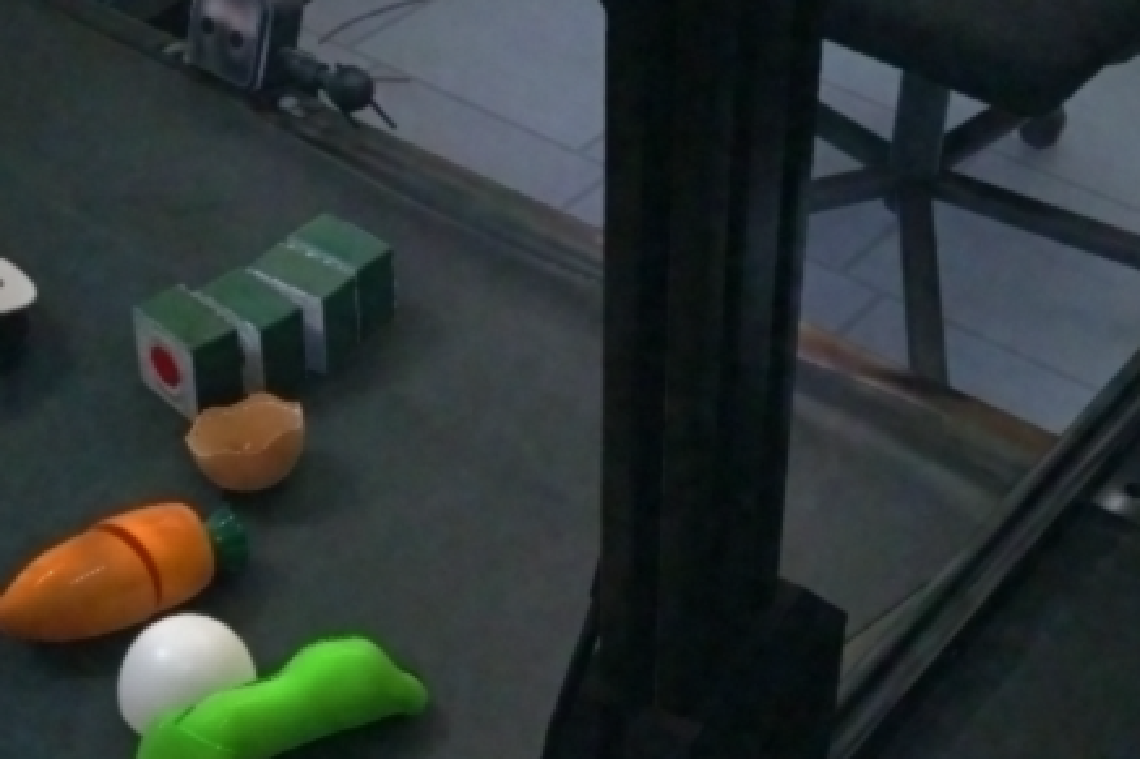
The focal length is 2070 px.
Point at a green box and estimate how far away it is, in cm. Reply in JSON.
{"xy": [379, 303], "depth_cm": 81.3}
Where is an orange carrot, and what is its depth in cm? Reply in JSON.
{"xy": [215, 543], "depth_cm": 69.5}
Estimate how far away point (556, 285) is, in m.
0.85
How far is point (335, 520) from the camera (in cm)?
73.6
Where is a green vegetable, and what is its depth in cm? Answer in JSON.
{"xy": [296, 697], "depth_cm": 63.3}
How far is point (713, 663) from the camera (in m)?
0.41
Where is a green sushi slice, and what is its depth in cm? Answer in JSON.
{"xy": [249, 309], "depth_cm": 76.9}
